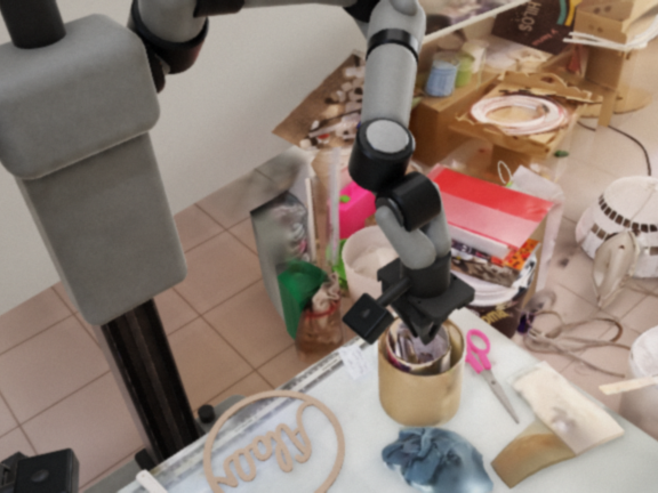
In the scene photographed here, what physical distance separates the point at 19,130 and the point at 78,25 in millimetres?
149

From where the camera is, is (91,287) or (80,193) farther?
(91,287)

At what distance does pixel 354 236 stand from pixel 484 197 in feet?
1.27

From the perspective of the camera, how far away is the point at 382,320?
2.454 feet

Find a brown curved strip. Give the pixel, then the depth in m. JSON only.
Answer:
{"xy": [548, 451], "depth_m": 0.866}

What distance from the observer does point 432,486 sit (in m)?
0.83

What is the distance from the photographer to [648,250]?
85.56 inches

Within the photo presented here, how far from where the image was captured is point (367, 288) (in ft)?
6.38

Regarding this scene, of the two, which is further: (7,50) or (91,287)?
(91,287)

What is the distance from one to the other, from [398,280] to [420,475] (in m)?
0.24

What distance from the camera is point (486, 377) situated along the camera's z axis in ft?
3.16

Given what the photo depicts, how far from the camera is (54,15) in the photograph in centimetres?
77.1

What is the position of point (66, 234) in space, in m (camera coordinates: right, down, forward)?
(-0.337, -0.015, 0.895)

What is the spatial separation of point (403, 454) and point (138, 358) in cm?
60.0

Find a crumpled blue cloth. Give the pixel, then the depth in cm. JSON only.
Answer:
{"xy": [423, 446], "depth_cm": 85.6}

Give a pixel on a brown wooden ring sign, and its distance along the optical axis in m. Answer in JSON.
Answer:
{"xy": [336, 467], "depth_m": 0.881}

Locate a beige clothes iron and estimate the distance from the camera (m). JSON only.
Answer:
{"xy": [614, 273], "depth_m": 2.091}

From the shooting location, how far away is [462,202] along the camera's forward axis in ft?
6.31

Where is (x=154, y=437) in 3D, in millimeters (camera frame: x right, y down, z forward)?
(-346, 380, 1383)

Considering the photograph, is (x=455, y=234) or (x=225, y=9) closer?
(x=225, y=9)

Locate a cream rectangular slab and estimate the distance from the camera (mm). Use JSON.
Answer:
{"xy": [572, 413], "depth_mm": 897}

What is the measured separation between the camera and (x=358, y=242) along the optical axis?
6.742 feet
